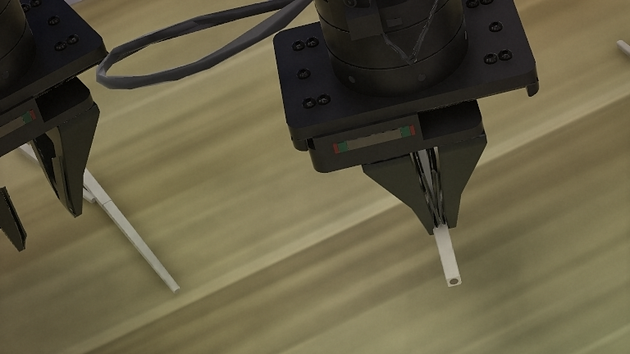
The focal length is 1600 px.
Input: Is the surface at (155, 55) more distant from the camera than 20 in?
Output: yes
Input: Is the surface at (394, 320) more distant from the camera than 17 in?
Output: yes
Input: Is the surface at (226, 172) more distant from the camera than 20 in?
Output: yes
